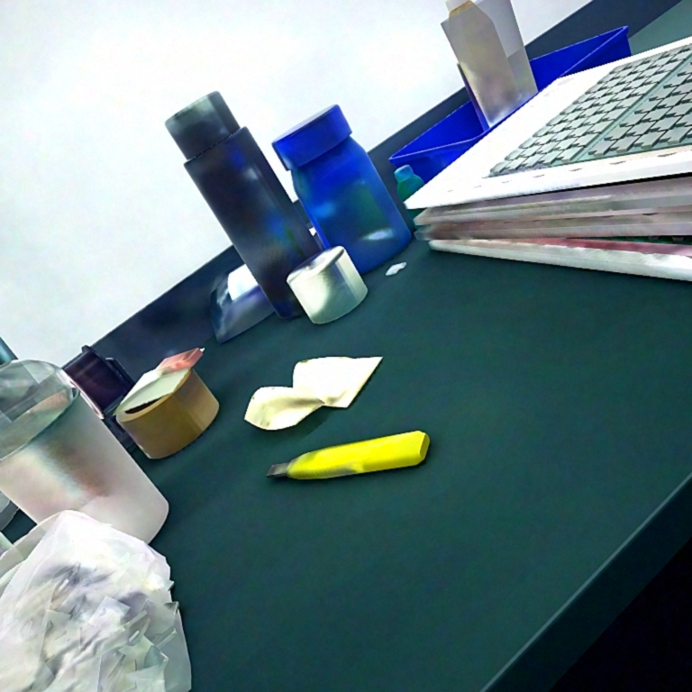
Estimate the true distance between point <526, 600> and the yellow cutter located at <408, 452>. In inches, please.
5.0 in
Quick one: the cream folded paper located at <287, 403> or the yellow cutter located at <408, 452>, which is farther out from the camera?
the cream folded paper
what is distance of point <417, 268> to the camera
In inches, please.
25.6 in
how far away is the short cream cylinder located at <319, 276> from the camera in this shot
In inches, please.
24.5 in
